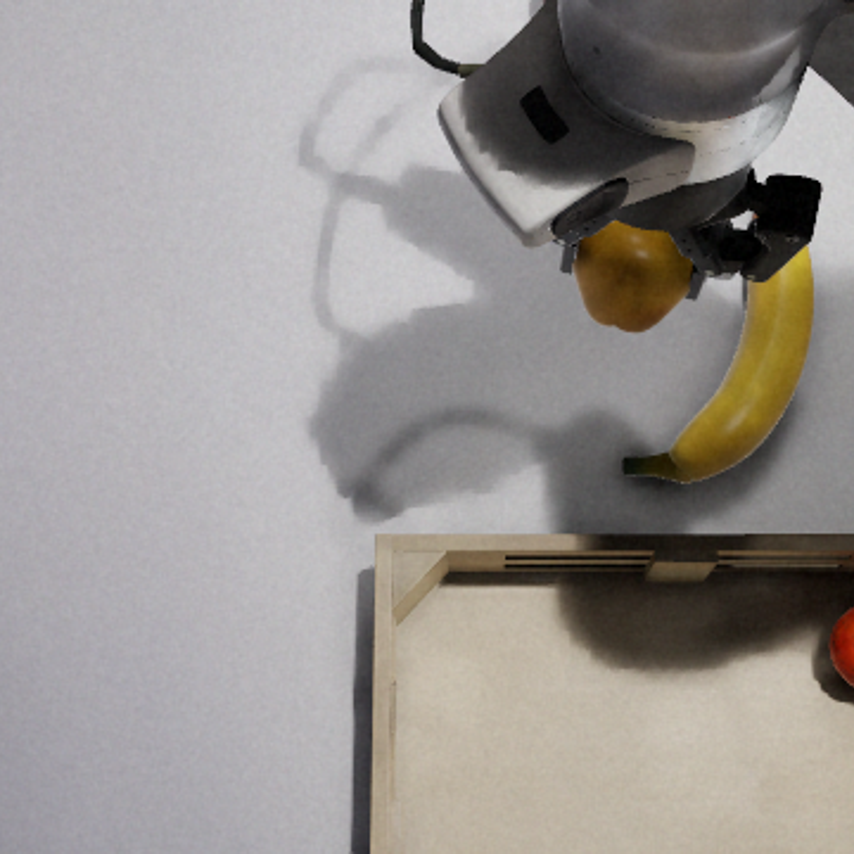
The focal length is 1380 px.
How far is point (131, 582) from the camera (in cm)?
73.9
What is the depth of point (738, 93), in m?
0.447
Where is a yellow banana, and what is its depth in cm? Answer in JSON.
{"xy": [743, 413], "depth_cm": 71.2}
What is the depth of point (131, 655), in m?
0.726
